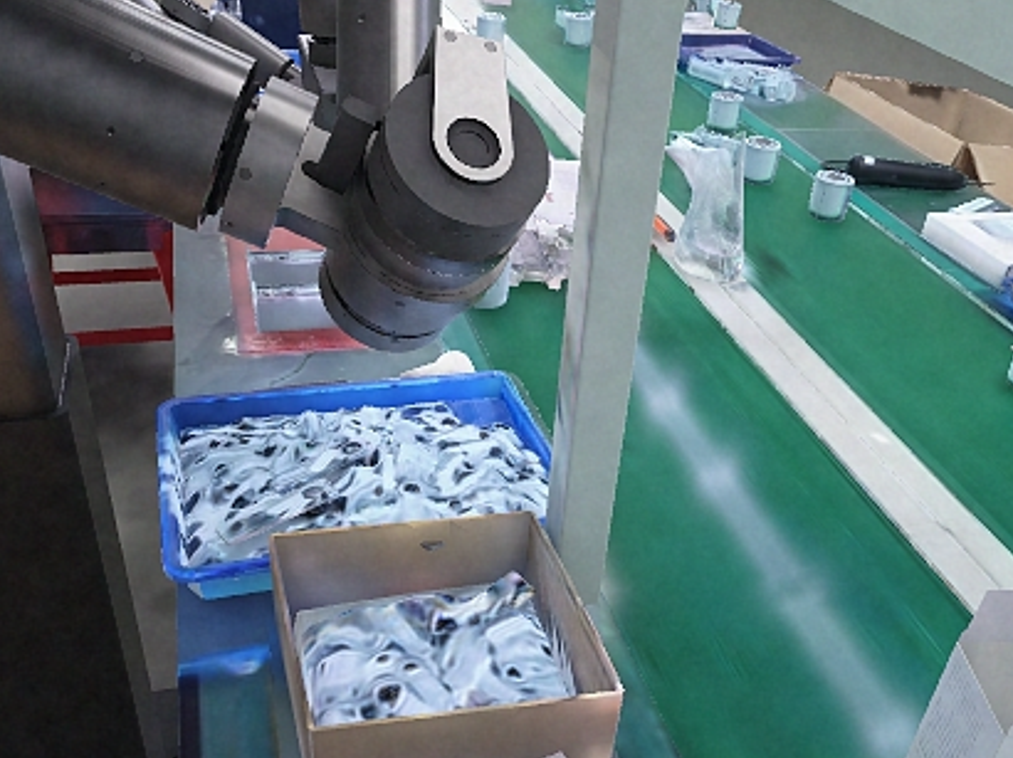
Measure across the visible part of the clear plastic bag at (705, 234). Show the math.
Actual size ~ 15.9 cm
Edges: (705, 153), (705, 281)
Size in pixels = 281 - 153 = 128 px
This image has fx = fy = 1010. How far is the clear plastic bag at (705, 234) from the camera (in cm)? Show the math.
Distance = focal length * actual size / size in pixels = 1010 * 15.9 / 128 = 125.5 cm
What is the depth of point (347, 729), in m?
0.565
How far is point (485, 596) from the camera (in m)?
0.731
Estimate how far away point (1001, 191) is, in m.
1.792
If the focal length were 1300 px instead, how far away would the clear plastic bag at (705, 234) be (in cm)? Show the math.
Distance = focal length * actual size / size in pixels = 1300 * 15.9 / 128 = 161.5 cm
